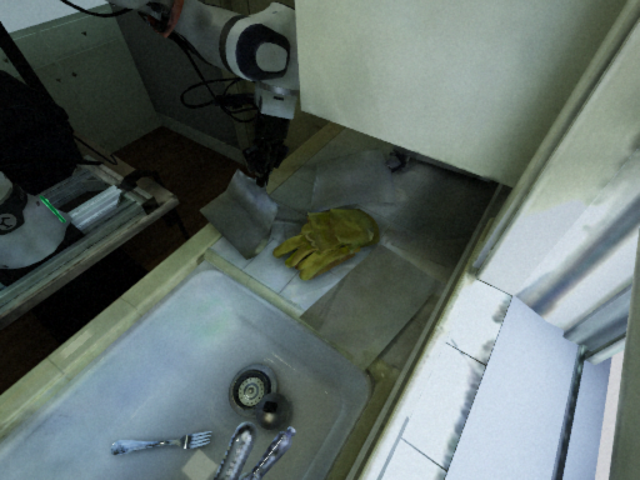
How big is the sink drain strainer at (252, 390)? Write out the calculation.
Physical span: about 8.0 cm
Opposite edges: (232, 390), (267, 390)
Apparent span = 267 - 232 = 35 px
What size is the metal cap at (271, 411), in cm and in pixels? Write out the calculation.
Physical span: about 7.3 cm
Opposite edges: (256, 411), (289, 411)
Apparent span = 289 - 256 = 33 px
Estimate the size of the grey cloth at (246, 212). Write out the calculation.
Physical span: about 14.9 cm
Opposite edges: (223, 236), (267, 192)
Apparent span = sqrt((267 - 223)^2 + (236 - 192)^2) = 62 px
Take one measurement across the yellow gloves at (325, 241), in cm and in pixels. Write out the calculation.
Physical span: about 14.4 cm
Opposite edges: (310, 212), (338, 264)
Apparent span = sqrt((338 - 310)^2 + (264 - 212)^2) = 59 px
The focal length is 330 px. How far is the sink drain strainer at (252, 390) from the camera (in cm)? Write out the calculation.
Depth = focal length * physical span / apparent span = 330 * 8.0 / 35 = 75.4 cm
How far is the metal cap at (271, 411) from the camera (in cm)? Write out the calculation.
Depth = focal length * physical span / apparent span = 330 * 7.3 / 33 = 73.0 cm
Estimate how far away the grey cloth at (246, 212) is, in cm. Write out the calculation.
Depth = focal length * physical span / apparent span = 330 * 14.9 / 62 = 79.3 cm
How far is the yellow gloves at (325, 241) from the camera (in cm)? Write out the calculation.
Depth = focal length * physical span / apparent span = 330 * 14.4 / 59 = 80.5 cm
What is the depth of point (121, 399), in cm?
70.8
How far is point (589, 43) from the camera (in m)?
0.28
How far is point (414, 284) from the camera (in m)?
0.72
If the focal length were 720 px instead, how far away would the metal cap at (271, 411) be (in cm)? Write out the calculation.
Depth = focal length * physical span / apparent span = 720 * 7.3 / 33 = 159.3 cm
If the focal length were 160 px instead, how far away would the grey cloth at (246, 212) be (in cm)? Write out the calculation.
Depth = focal length * physical span / apparent span = 160 * 14.9 / 62 = 38.5 cm
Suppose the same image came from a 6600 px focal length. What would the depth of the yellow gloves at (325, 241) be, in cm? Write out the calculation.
Depth = focal length * physical span / apparent span = 6600 * 14.4 / 59 = 1610.8 cm
